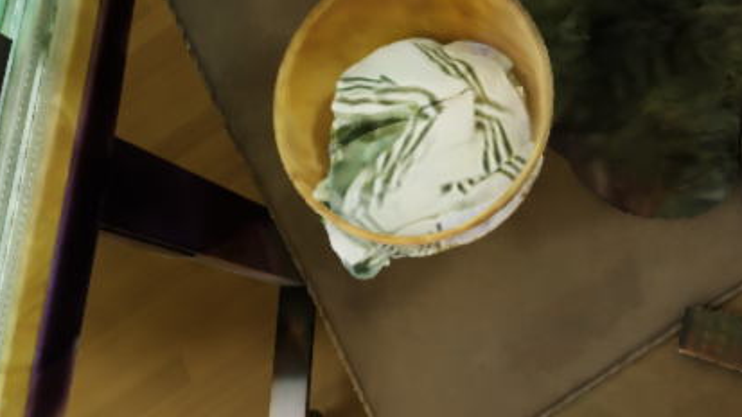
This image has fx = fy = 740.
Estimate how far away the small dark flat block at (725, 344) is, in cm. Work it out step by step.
Physical size ≈ 5.1 cm
Opposite edges: (720, 363), (734, 314)
Size in pixels = sqrt((734 - 720)^2 + (363 - 314)^2) = 51 px
Distance from the camera = focal length * physical size / size in pixels = 740 * 5.1 / 51 = 74.0 cm
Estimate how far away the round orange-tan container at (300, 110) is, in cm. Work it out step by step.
Physical size ≈ 28.2 cm
Opposite edges: (278, 150), (547, 57)
Size in pixels = sqrt((547 - 278)^2 + (150 - 57)^2) = 285 px
Distance from the camera = focal length * physical size / size in pixels = 740 * 28.2 / 285 = 73.2 cm
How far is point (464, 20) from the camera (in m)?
0.799
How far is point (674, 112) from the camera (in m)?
0.819
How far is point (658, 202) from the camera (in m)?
0.811
